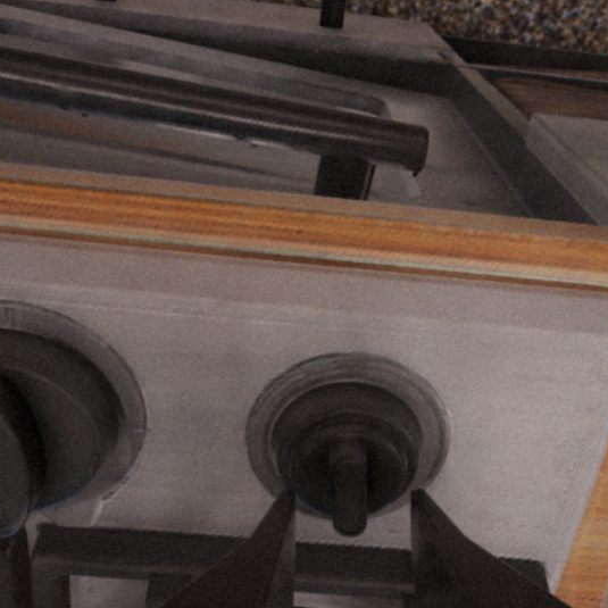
So which is further, the stove knob at column 347, row 481 or the oven door at column 82, row 0? Answer in JSON.
=> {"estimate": "oven door"}
depth check: the surface at column 153, row 529 beyond the surface at column 467, row 147? Answer in JSON.
=> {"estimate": false}
What is the distance between the camera and the surface at column 421, row 338, in mm? Answer in JSON.
=> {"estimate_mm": 173}
What distance separates the surface at column 308, row 449 from the camera, in mm? Answer in JSON.
=> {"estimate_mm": 170}
How far away does the surface at column 94, row 232 sit from the point where this was shot, in mm? Answer in JSON.
=> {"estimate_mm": 176}
How far away does the surface at column 265, row 128 sit from the point where this was shot, in mm? Answer in JSON.
=> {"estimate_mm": 220}
